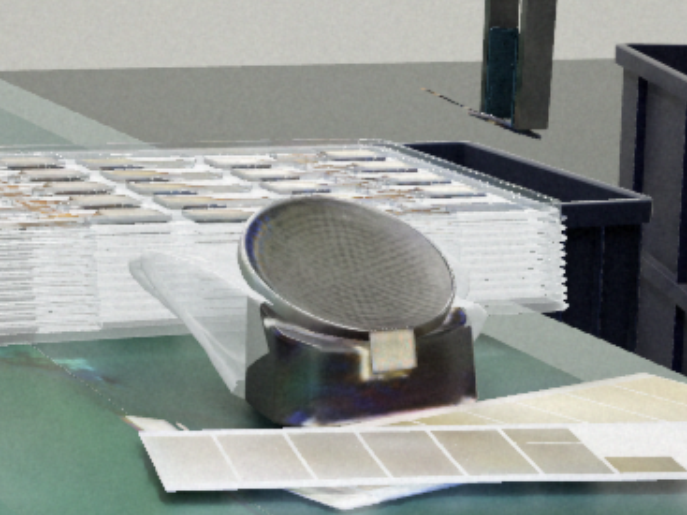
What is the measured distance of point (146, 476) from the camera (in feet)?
4.099

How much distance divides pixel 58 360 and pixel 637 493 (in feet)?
1.221

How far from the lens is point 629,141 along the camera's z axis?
11.145 ft

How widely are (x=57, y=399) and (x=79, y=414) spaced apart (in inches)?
1.30

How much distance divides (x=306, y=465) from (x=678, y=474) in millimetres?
172

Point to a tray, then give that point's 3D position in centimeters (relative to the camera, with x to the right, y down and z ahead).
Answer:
(175,188), at (-10.4, -4.3, 167.8)

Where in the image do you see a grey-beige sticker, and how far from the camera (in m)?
(657, 465), 1.269 m

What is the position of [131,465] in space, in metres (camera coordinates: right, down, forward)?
(-0.098, 0.097, 1.268)

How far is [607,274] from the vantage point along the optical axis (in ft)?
8.713

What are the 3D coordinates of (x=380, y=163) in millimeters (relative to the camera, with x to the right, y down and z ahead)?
(25, -62, 1813)

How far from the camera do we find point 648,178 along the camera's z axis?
3301 millimetres

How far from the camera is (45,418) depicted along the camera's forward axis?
4.428 ft

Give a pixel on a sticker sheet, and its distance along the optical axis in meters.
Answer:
(354, 456), 1.271 meters

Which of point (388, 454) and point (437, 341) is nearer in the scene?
point (388, 454)

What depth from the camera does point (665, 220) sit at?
321.8 cm

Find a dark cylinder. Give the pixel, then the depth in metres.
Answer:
(322, 278), 1.380 metres

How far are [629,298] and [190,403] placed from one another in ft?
4.376

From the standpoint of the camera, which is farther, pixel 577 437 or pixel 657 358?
pixel 657 358

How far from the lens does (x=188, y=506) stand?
1203mm

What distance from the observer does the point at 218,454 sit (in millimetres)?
1267

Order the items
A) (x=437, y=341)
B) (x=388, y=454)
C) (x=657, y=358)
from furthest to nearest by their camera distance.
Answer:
(x=657, y=358) > (x=437, y=341) > (x=388, y=454)
